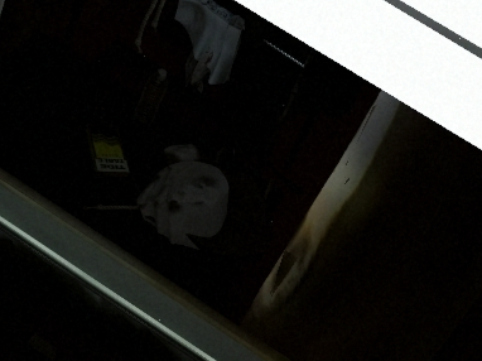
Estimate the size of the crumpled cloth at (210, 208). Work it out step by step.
Real size ≈ 35.9 cm
Opposite edges: (154, 177), (269, 241)
Size in the image = √((269 - 154)² + (241 - 177)²) = 132 px
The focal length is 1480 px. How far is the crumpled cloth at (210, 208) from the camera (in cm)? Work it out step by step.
Depth = focal length × real size / size in the image = 1480 × 35.9 / 132 = 402.5 cm
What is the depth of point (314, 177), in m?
4.982
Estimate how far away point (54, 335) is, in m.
4.198
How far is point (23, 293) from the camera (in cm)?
427.3
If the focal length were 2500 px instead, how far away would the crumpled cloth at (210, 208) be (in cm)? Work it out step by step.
Depth = focal length × real size / size in the image = 2500 × 35.9 / 132 = 679.9 cm
